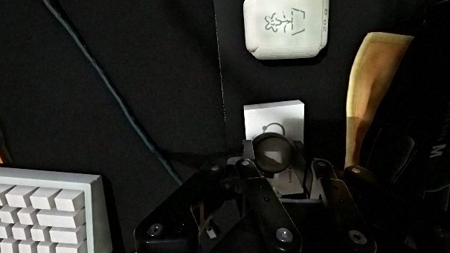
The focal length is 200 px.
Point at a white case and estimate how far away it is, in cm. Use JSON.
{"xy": [288, 20], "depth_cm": 13.3}
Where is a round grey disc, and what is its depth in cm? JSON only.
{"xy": [273, 159], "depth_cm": 16.1}
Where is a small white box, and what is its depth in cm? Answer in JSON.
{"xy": [280, 114], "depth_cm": 16.0}
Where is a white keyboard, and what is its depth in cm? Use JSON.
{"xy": [33, 228], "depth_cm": 20.3}
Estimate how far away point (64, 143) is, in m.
0.210
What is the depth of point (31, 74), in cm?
18.7
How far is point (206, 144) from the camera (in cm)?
20.7
